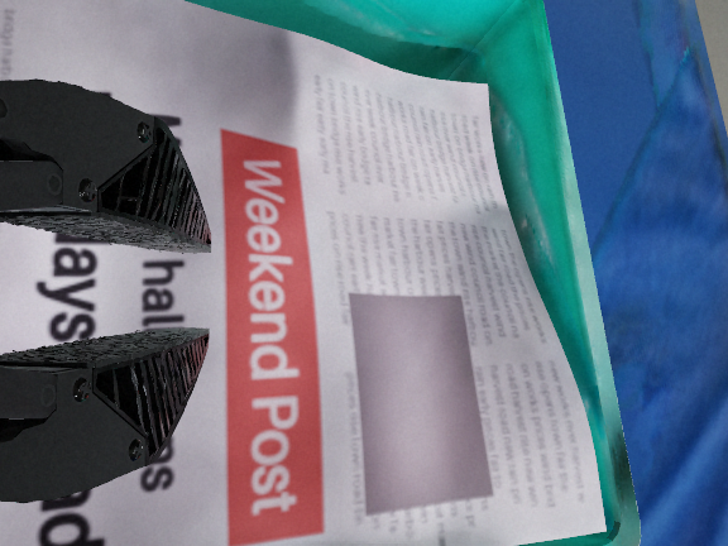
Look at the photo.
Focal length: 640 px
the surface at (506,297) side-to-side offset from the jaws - right: 0.094 m
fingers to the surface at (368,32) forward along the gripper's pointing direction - 0.166 m
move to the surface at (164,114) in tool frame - left: 0.038 m; up: 0.069 m; forward: 0.049 m
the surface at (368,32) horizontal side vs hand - right
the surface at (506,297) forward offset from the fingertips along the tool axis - 0.122 m
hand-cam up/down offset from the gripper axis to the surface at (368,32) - up: 0.147 m
